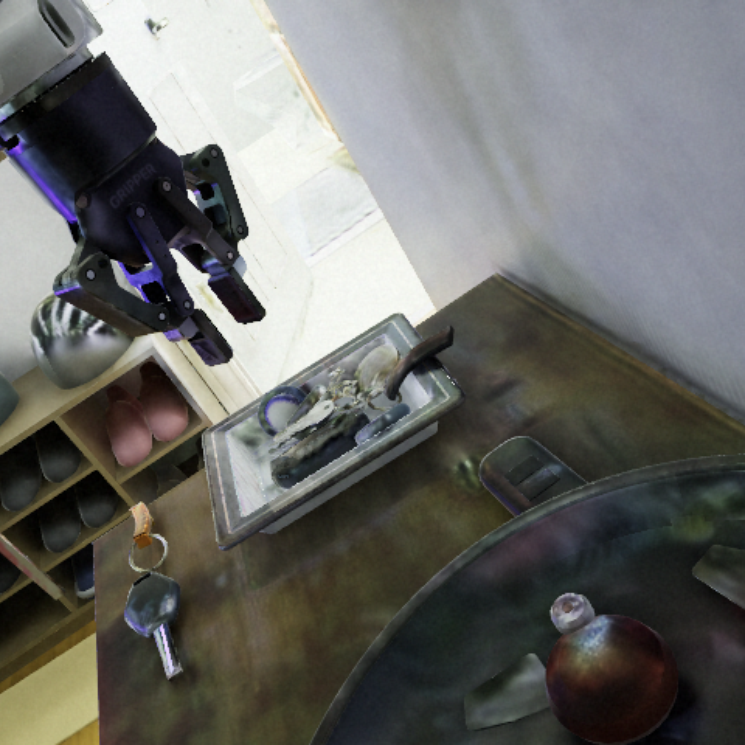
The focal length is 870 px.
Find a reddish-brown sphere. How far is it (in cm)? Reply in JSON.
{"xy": [613, 675], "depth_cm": 29.2}
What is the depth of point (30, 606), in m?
2.04
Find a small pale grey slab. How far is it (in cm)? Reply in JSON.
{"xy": [488, 710], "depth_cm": 33.1}
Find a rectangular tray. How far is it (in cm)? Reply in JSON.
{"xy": [261, 500], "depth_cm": 54.2}
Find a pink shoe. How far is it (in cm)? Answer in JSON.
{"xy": [124, 426], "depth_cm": 190.9}
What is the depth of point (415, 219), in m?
0.79
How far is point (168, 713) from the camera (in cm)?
44.4
